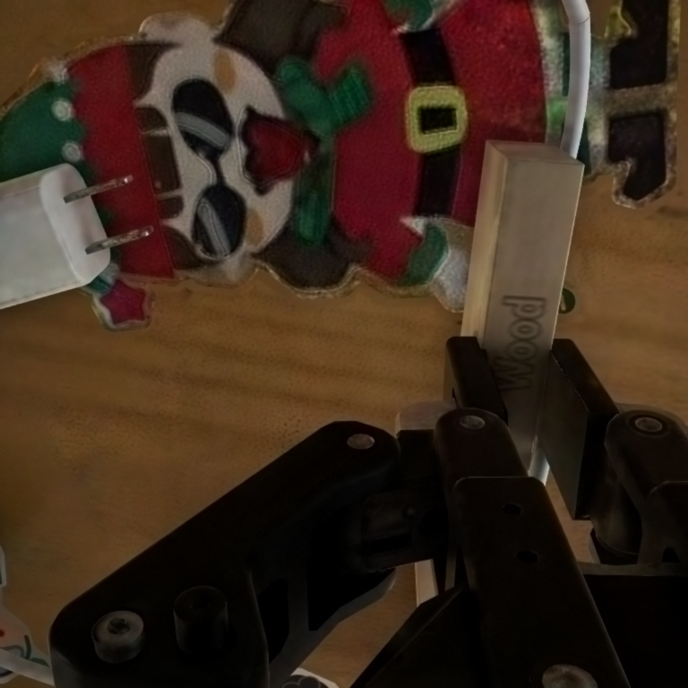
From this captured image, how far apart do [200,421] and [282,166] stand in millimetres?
75

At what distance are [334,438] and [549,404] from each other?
5.8cm

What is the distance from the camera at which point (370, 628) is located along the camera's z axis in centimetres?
24.4

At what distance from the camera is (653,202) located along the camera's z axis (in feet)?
0.628

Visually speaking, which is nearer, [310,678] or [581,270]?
[581,270]

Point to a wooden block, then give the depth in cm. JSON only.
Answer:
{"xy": [508, 227], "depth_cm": 14.7}

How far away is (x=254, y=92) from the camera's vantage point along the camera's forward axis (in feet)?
0.601

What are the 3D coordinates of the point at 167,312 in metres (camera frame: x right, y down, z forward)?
(-0.047, -0.008, 0.205)

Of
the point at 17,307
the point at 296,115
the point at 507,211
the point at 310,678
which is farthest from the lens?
the point at 310,678

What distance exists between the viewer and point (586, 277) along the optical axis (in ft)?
0.653

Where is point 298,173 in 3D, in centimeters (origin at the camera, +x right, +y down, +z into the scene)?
(-1.1, -4.2, 19.0)

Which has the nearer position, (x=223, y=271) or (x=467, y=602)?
(x=467, y=602)

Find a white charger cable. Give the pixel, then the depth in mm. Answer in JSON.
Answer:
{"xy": [581, 34], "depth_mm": 143}

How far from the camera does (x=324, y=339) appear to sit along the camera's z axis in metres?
0.207

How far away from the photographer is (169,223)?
0.195 metres

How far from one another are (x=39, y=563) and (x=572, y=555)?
197 millimetres

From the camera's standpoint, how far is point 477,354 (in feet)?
0.508

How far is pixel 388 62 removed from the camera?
180 mm

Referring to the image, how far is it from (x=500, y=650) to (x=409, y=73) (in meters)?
0.142
